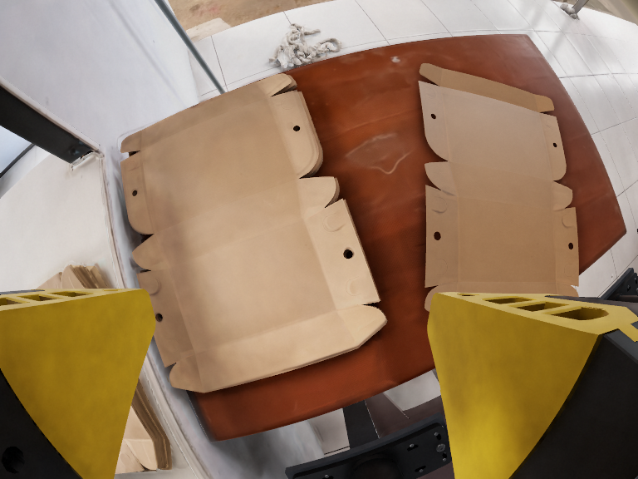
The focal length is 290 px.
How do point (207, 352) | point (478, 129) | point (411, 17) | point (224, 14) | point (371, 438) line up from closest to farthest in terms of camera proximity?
point (207, 352) < point (371, 438) < point (478, 129) < point (411, 17) < point (224, 14)

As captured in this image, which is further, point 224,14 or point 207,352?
point 224,14

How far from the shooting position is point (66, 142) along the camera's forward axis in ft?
0.899

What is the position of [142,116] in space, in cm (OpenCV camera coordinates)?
(-37.5, -26.2, 51.0)

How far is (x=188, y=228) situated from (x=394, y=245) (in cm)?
24.8

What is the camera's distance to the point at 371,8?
3.983ft

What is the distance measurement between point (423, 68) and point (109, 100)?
51.3cm

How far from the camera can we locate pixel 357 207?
1.144 ft

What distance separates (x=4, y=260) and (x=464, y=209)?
736 mm

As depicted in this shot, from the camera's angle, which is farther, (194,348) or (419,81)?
(419,81)

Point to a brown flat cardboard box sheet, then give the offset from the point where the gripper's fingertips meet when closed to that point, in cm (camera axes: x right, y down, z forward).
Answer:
(490, 239), offset (23.5, -2.1, 25.7)

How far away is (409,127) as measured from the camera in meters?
0.364

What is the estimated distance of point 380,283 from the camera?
1.104 ft

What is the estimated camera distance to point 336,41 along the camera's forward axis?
115.3 centimetres

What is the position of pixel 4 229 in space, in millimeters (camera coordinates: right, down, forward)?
(-555, -17, 305)

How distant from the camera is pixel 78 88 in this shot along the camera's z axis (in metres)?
0.285

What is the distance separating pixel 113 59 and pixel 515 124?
2.410ft

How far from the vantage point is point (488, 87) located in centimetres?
36.9
